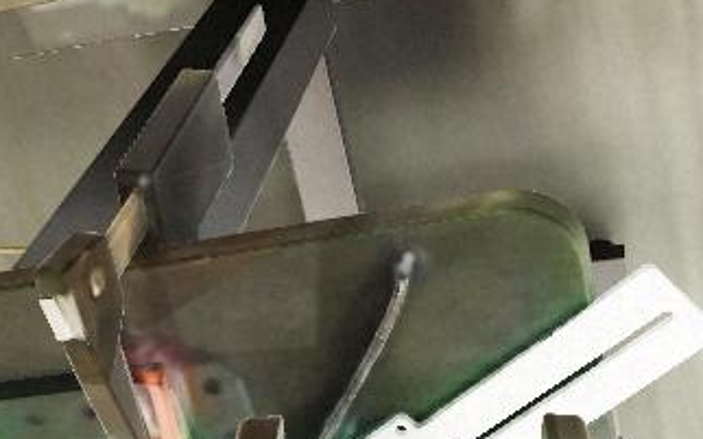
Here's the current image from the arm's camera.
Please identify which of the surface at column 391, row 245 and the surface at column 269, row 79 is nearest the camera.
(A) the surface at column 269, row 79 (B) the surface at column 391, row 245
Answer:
(B) the surface at column 391, row 245
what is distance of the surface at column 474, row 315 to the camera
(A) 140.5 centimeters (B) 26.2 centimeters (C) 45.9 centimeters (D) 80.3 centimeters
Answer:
(C) 45.9 centimeters
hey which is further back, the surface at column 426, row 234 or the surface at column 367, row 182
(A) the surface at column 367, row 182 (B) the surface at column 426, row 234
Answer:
(A) the surface at column 367, row 182
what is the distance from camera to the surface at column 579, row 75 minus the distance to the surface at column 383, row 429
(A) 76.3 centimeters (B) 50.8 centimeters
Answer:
(A) 76.3 centimeters
